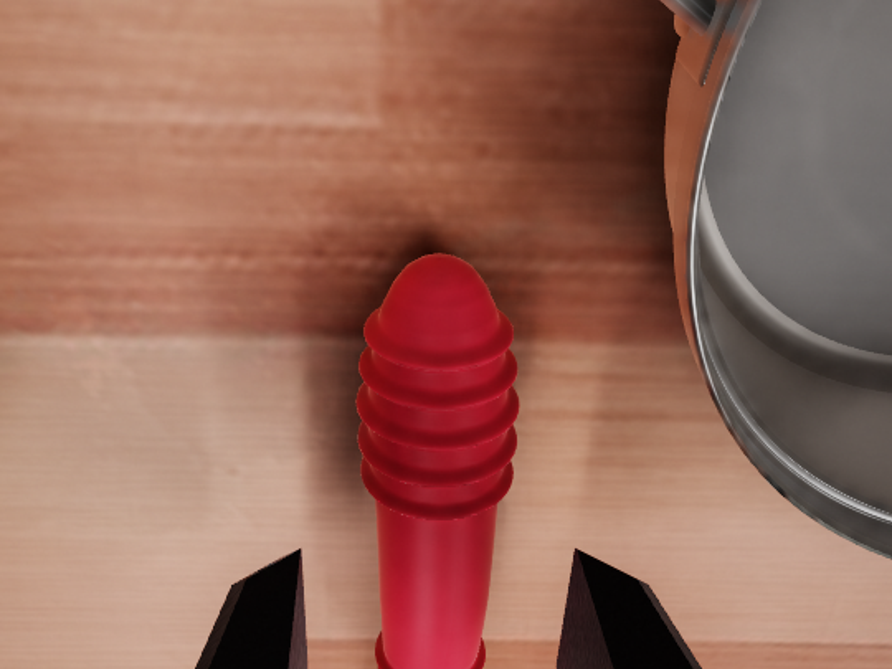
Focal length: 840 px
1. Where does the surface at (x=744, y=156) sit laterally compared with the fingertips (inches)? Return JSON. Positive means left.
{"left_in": -1.5}
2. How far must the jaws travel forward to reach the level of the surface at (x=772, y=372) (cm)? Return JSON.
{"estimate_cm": 1.2}
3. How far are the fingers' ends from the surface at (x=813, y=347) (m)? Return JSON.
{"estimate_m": 0.066}
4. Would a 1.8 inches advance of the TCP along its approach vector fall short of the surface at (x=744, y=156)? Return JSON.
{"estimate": false}
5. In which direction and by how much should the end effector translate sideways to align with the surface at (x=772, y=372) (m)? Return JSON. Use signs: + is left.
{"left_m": -0.046}
